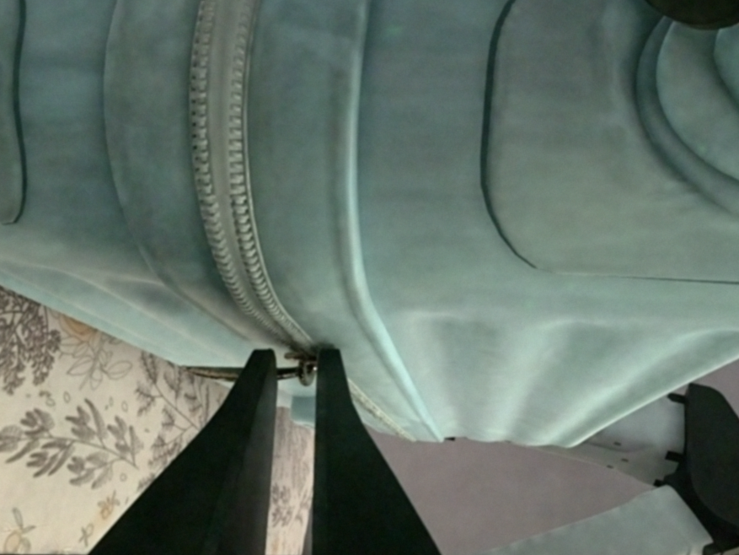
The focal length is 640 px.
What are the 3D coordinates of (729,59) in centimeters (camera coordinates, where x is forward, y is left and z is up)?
(9.7, -5.4, 3.3)

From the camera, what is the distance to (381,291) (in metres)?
0.128

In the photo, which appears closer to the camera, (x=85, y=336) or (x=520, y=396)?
(x=520, y=396)

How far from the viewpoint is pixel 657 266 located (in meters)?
0.109

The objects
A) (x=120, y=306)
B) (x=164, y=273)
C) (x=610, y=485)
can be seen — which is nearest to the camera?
(x=164, y=273)

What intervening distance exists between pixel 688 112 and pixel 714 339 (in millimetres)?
70

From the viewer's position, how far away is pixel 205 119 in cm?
10.5

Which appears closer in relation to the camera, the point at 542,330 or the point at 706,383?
the point at 542,330

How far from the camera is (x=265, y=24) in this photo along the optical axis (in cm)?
10.6

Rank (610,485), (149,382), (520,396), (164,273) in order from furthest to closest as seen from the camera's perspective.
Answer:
(610,485), (149,382), (520,396), (164,273)

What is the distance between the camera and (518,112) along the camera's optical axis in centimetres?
10.1

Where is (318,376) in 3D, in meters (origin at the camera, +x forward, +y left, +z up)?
(0.151, 0.012, -0.023)

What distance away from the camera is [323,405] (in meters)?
0.140

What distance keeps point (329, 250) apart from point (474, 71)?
0.128ft

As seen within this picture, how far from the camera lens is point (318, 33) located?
0.104 meters

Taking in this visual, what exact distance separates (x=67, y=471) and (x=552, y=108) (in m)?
0.262

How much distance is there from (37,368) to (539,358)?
193 millimetres

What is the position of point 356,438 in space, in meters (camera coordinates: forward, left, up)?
(0.131, 0.003, -0.033)

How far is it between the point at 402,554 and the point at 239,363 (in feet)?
0.550

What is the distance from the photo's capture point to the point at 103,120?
0.381ft

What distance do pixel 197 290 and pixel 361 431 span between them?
46 millimetres

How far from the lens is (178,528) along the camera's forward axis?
4.30 inches

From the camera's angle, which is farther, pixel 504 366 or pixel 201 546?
pixel 504 366
